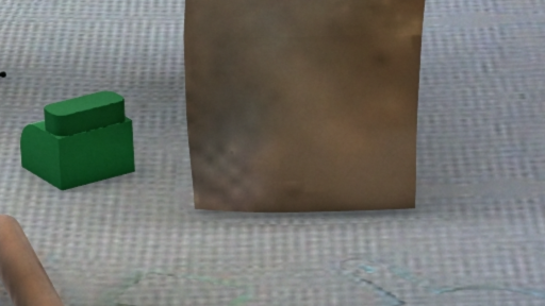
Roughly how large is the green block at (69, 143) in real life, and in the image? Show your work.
Actual size ≈ 8.8 cm
Edges: (21, 156), (133, 128)
Apparent size = √((133 - 21)² + (156 - 128)²) = 115 px
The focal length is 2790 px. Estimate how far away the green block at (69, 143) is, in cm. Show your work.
Depth = focal length × actual size / apparent size = 2790 × 8.8 / 115 = 213.5 cm
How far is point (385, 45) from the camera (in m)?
1.902
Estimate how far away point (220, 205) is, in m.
1.964
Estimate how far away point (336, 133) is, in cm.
192.7
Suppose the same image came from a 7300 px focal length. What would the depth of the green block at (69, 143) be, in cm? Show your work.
Depth = focal length × actual size / apparent size = 7300 × 8.8 / 115 = 558.6 cm
